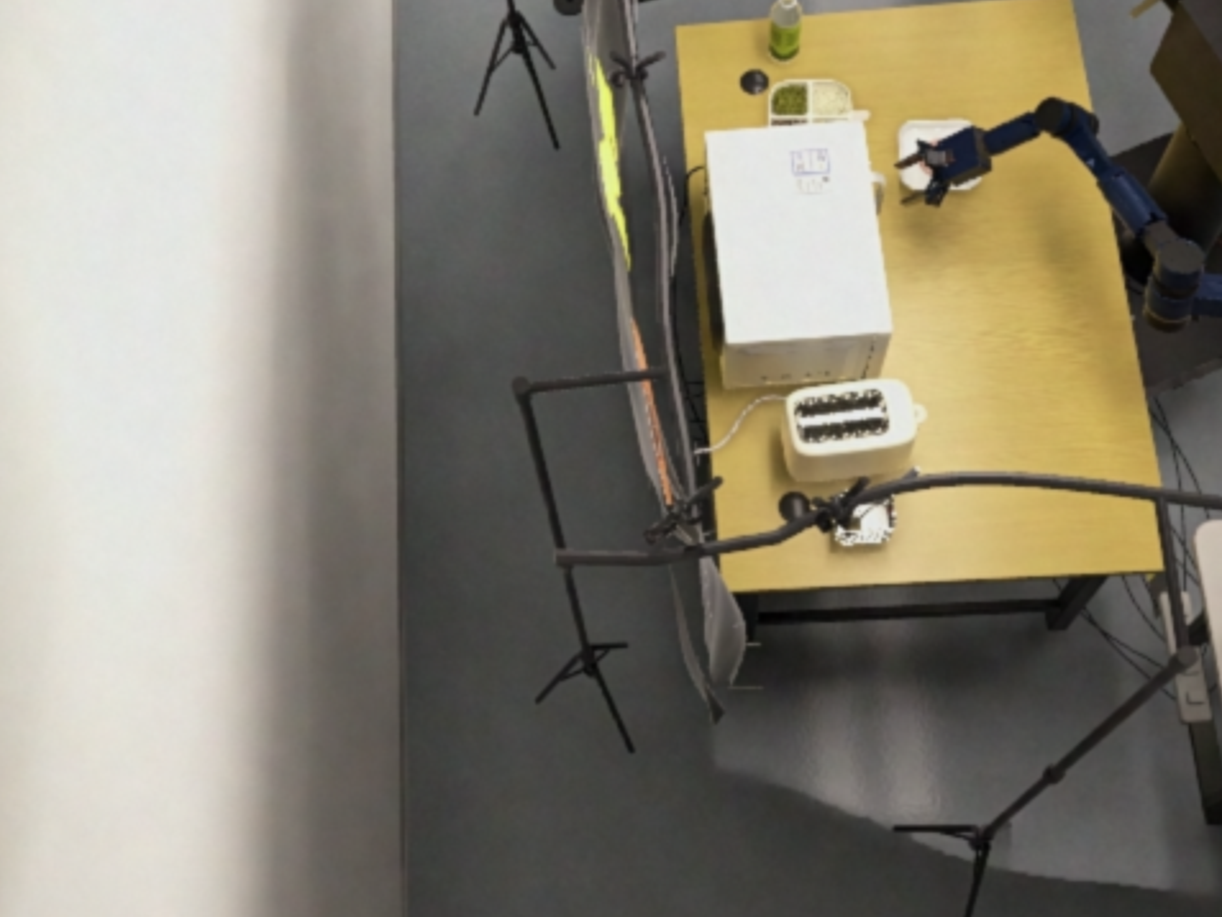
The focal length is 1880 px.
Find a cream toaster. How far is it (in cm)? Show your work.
Position in the image: (844, 446)
Edge pixels: (781, 438), (924, 420)
Size in the image = sqrt((924 - 781)^2 + (438 - 420)^2) = 144 px
Real size: about 25.4 cm
Distance from the camera = focal length * real size / size in the image = 1880 * 25.4 / 144 = 331.6 cm
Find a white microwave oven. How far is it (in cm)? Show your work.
Position in the image: (764, 226)
Edge pixels: (787, 126), (805, 383)
Size in the image = sqrt((805 - 787)^2 + (383 - 126)^2) = 258 px
Real size: about 47.6 cm
Distance from the camera = focal length * real size / size in the image = 1880 * 47.6 / 258 = 346.9 cm
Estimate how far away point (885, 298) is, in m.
3.321
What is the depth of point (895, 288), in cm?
359.2
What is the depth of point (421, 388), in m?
4.387
